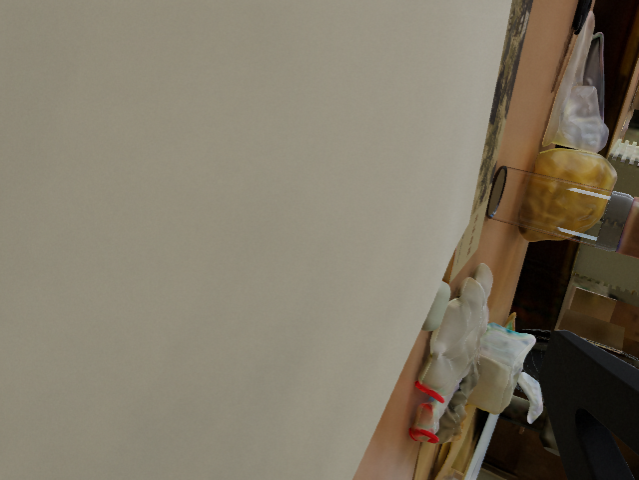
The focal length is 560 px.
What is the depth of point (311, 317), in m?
0.130
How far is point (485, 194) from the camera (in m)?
0.571
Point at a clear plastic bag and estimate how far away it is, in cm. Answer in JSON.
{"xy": [582, 84], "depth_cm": 96.0}
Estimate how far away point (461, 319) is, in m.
0.616
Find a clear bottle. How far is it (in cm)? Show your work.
Position in the image: (535, 205)
Endpoints: (552, 235), (565, 180)
Size in pixels = sqrt((565 - 552)**2 + (235 - 180)**2) = 57 px
Actual size ~ 6.6 cm
Distance = focal length * actual size / size in pixels = 560 * 6.6 / 57 = 64.8 cm
